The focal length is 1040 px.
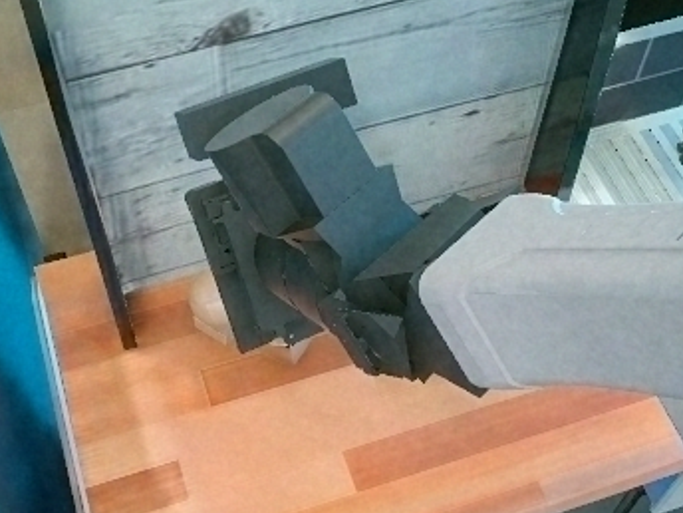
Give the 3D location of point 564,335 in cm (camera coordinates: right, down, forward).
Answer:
(7.6, 2.7, 35.6)

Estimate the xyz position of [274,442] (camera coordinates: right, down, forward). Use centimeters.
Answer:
(-4.5, 12.7, 71.2)

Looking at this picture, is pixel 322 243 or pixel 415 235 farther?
pixel 322 243

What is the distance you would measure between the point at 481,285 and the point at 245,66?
0.976 feet

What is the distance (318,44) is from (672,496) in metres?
0.418

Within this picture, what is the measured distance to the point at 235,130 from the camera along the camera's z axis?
1.582 ft

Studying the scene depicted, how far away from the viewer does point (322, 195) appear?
0.451m

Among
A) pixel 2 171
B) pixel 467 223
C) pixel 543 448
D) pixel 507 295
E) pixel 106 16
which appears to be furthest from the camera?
pixel 2 171

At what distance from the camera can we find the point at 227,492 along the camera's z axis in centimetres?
69.1

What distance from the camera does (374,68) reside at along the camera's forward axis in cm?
66.3

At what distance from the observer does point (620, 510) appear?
2.762ft

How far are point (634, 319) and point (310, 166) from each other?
172mm

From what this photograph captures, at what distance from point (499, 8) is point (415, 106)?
0.089 metres

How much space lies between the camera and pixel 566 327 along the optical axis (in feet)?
1.155

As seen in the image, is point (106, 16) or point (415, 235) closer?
point (415, 235)

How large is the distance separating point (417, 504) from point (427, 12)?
1.037 ft

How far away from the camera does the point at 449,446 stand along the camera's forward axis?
71.4 cm

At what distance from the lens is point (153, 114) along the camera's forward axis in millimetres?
626

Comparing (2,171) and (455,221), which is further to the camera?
(2,171)

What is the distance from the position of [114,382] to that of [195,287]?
0.301 feet

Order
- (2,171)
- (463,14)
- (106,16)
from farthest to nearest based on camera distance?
(2,171) > (463,14) > (106,16)

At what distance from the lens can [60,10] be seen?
0.538 m

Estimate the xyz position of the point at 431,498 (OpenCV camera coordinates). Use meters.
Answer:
(0.060, 0.159, 0.693)
